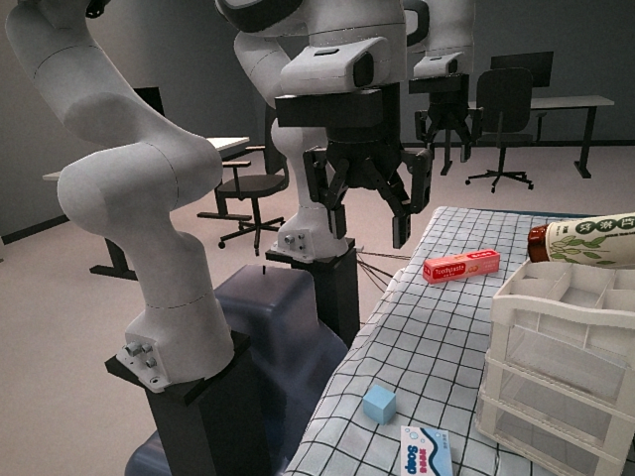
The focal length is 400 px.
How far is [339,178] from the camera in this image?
16.49 inches

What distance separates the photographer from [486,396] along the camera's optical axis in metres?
0.52

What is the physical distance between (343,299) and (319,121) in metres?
0.83

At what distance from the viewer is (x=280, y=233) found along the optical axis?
1.11 metres

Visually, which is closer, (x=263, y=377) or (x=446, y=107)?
(x=446, y=107)

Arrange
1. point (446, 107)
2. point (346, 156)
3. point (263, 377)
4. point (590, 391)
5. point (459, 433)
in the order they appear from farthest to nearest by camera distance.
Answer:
point (263, 377) → point (446, 107) → point (459, 433) → point (590, 391) → point (346, 156)

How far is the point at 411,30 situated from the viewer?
0.73 metres

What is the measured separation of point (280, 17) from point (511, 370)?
46.1 cm

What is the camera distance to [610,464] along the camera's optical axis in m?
0.43

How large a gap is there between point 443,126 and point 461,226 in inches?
19.83

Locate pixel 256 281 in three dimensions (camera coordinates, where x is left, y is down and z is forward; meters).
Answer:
(0.146, 0.103, 0.945)

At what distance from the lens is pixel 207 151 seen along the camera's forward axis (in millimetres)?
629

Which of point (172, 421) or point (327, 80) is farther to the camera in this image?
point (172, 421)

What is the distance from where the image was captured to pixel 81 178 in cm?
48.1

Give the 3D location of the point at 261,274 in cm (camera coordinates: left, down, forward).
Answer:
(13.8, 8.9, 97.6)

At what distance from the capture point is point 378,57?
1.064 feet

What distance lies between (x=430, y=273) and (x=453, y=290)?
0.06 m
